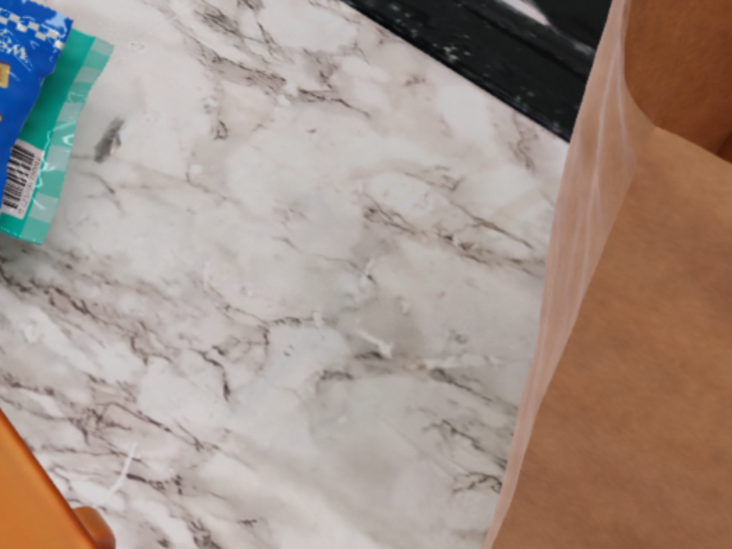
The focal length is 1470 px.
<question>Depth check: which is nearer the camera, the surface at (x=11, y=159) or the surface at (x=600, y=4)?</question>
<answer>surface at (x=11, y=159)</answer>
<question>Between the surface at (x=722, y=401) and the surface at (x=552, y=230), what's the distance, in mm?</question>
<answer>123</answer>
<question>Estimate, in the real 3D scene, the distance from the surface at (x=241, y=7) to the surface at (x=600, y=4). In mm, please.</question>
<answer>212</answer>
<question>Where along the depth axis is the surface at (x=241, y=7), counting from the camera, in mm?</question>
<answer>802</answer>
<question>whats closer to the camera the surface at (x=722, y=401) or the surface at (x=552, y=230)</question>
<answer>surface at (x=722, y=401)</answer>
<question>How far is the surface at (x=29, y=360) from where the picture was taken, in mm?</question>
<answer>650</answer>
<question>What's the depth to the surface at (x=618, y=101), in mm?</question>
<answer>407</answer>
